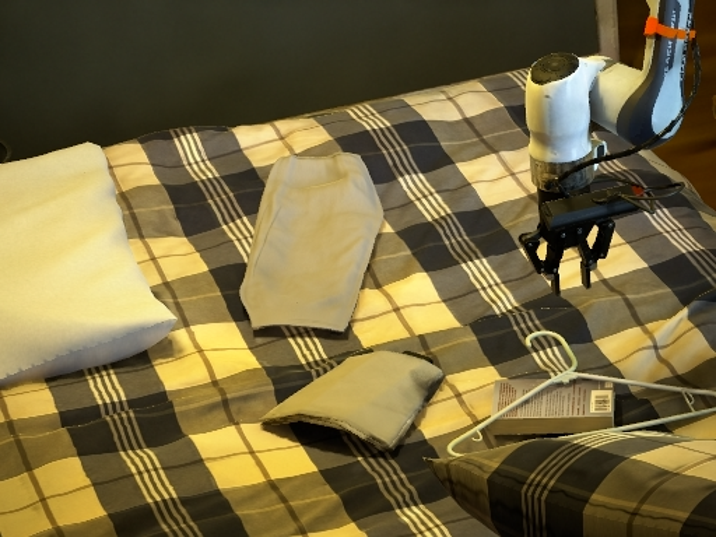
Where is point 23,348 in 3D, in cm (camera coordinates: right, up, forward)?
(-49.7, -11.9, 411.4)

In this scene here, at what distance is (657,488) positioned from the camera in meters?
3.26

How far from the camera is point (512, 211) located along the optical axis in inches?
176.26

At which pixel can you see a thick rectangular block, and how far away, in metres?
(550, 407), 3.912 metres

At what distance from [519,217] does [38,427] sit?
35.50 inches

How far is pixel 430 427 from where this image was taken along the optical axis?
3947mm

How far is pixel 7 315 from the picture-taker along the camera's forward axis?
4138 millimetres

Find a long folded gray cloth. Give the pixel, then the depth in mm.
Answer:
[309, 245], 4405 mm

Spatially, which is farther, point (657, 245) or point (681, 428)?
point (657, 245)

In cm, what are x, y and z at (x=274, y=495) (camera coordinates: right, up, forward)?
(-11.4, -31.2, 381.6)

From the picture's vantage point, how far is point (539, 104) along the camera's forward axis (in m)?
3.78

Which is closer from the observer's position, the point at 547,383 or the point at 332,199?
the point at 547,383

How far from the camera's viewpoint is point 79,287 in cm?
420.9

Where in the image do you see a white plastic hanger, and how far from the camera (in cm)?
(558, 379), 395.6 cm

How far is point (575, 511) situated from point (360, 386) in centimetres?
72.5

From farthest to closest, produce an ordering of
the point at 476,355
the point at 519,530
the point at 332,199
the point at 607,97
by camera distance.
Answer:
1. the point at 332,199
2. the point at 476,355
3. the point at 607,97
4. the point at 519,530

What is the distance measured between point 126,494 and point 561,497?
75.0 cm

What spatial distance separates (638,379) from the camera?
13.199 ft

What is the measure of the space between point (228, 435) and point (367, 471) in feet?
0.73

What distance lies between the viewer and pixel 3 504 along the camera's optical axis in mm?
3842

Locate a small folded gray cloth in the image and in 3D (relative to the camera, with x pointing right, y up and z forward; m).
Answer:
(379, 406), at (0.031, -0.196, 3.945)
